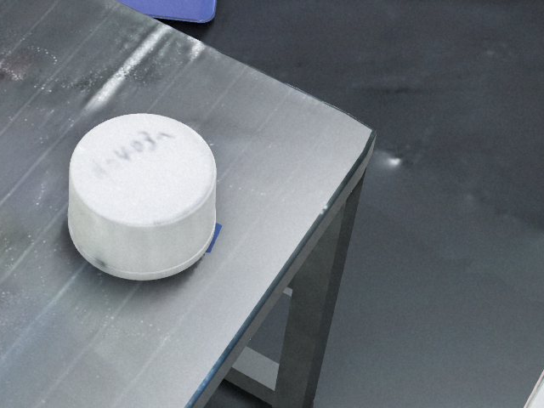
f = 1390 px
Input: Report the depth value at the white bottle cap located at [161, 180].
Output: Roughly 362 mm from the viewpoint.
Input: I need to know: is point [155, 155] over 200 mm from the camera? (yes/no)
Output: Yes
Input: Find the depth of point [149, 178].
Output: Somewhere near 362 mm.
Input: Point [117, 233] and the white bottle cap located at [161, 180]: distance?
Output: Around 18 mm, point to point.
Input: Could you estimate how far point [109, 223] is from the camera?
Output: Point [109, 223] sits about 355 mm away.
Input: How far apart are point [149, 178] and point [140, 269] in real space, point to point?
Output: approx 25 mm
